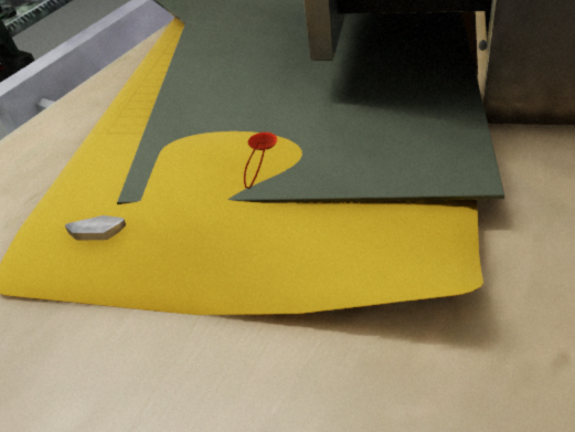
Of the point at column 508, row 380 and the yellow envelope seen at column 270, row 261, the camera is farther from the yellow envelope seen at column 270, row 261.
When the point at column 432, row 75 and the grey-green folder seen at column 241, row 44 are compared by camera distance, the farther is the grey-green folder seen at column 241, row 44.
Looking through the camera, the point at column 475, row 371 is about 0.247 m away.
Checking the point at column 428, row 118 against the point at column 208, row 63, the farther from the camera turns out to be the point at column 208, row 63.
